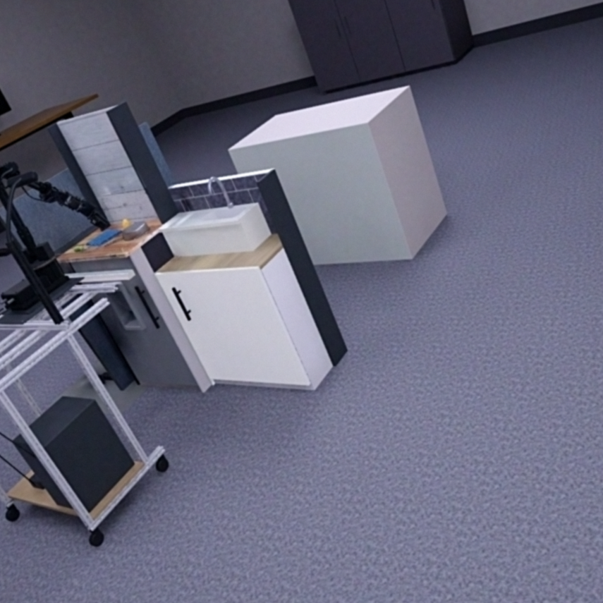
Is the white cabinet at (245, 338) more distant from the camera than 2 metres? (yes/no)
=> Yes.
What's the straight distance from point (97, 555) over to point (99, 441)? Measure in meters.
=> Roughly 0.32 metres.
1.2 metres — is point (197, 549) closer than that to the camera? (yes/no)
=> No.
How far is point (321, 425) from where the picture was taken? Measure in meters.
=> Roughly 2.18 metres.
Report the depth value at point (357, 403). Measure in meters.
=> Roughly 2.21 metres.
